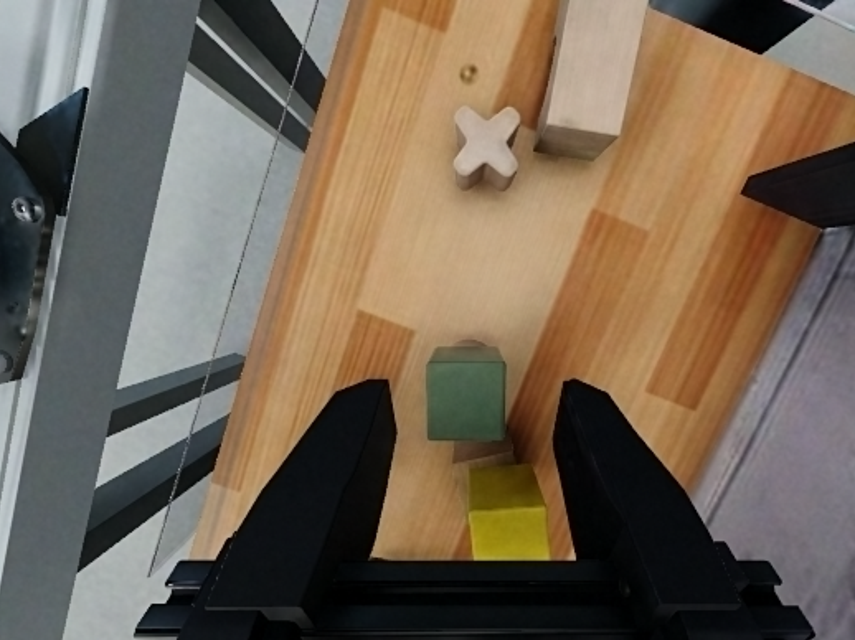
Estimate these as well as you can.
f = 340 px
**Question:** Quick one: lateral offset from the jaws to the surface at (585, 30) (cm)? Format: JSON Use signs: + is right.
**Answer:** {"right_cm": 4.2}

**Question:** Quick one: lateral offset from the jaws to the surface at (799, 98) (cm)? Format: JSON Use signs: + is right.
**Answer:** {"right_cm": 14.6}

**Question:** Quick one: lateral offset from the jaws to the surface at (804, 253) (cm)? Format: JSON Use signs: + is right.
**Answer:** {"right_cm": 15.8}

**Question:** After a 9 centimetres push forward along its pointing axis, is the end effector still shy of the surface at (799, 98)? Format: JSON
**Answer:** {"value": true}

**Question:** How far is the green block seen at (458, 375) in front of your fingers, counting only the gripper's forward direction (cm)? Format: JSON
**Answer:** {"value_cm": 2.2}

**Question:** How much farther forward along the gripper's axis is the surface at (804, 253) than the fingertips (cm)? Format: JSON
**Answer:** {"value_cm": 9.0}

